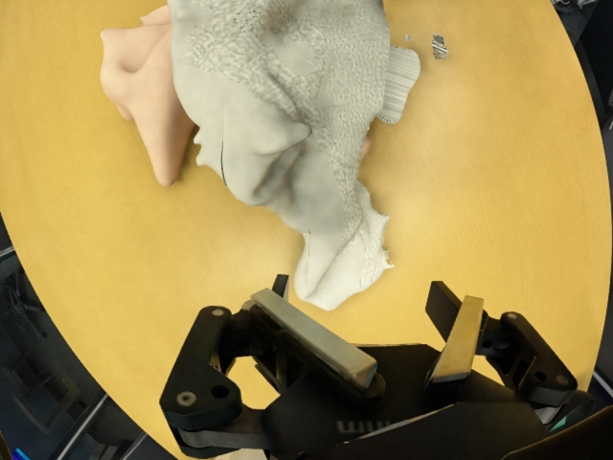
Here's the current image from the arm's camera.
[request] Is the light grey cloth at column 275, row 73 or is the surface at column 601, row 329 the farther one from the camera?
[reply] The surface at column 601, row 329
[request] At what distance from the camera does the surface at column 399, row 276 appear? No need to be exact.
[reply] 28 centimetres
[request] Quick one: the surface at column 342, row 298 nearer the lens than the surface at column 408, row 85? (yes/no)
[reply] No
[request] How far into the scene is the surface at column 214, row 418, counting from the camera? No need to be exact.
[reply] 6 centimetres
[request] The surface at column 278, row 36 and the surface at column 408, row 126: which is further from the camera?
[reply] The surface at column 408, row 126
